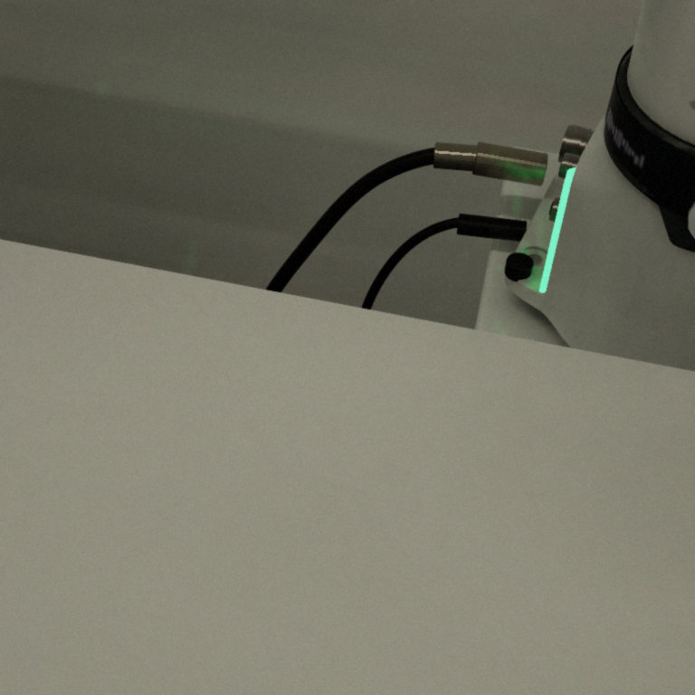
How much distance separates the camera from point (473, 630)?

461 mm

Identify the one closer to the camera: point (103, 346) or point (631, 312).

point (103, 346)

From the camera's point of view, which is nearer: point (511, 189) or point (680, 14)?

point (680, 14)

What distance separates point (48, 334) from the camera?

551 mm

Report the depth value at point (626, 562).

485 mm

How far is point (473, 630) to point (103, 346)?

193 mm

